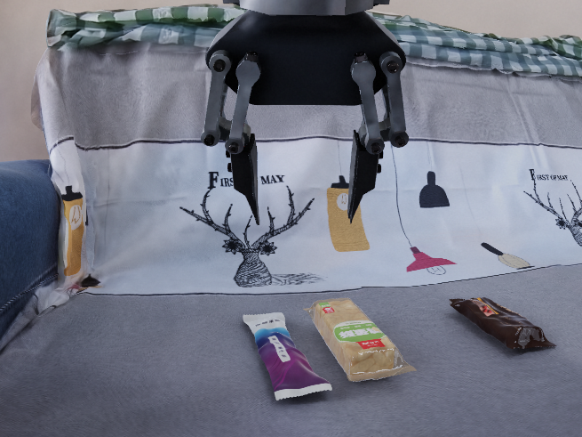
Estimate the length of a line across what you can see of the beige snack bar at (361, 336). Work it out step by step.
Real span ≈ 4.3 cm
Endpoints: (336, 359), (376, 325)
Apparent span = √((376 - 336)² + (359 - 325)²) = 52 px
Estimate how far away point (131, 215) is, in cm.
60.2
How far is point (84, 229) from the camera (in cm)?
52.9
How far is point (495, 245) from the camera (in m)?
0.655
